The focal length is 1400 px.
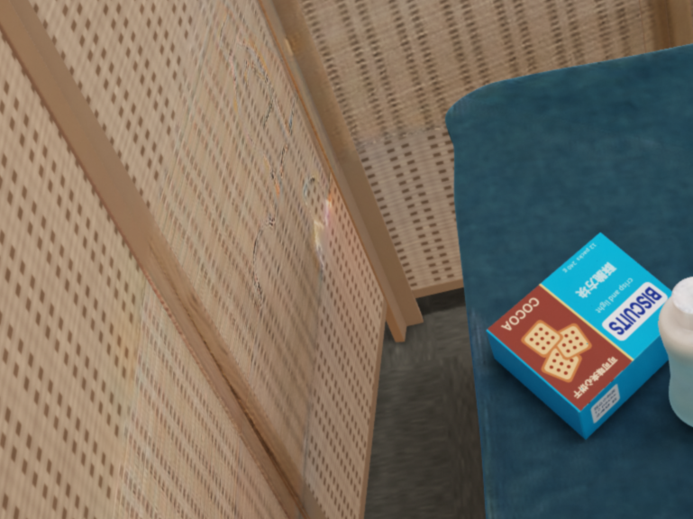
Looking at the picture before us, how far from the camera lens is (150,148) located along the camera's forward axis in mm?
1410

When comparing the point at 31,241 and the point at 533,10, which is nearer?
the point at 31,241

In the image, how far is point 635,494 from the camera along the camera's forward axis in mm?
1281

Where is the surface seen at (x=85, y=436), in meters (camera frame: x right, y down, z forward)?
(-0.218, 0.148, 1.161)

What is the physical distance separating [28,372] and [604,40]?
1124 millimetres

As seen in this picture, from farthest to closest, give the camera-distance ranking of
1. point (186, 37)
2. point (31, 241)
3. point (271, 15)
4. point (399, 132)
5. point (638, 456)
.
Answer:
point (399, 132) > point (271, 15) > point (186, 37) > point (638, 456) > point (31, 241)

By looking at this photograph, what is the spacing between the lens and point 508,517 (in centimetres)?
129.9

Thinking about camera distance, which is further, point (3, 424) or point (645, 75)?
point (645, 75)

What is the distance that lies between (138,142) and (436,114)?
71.9cm

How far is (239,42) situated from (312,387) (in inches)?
19.05

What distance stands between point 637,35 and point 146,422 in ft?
3.201

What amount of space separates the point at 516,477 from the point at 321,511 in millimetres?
601

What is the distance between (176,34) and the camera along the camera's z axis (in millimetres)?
1491

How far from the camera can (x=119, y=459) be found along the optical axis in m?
1.229

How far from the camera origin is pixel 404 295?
2316 millimetres

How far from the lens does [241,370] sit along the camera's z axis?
162.7 cm

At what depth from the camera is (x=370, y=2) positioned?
1.832 m

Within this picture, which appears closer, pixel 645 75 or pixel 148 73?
pixel 148 73

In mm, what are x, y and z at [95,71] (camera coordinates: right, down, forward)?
(-234, -175, 1299)

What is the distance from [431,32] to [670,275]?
2.007ft

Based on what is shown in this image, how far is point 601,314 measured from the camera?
135.2 cm

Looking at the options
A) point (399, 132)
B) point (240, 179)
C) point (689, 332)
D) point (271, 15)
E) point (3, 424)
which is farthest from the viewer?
point (399, 132)

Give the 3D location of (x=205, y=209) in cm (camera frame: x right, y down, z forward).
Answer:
(-15.5, -5.5, 154.6)
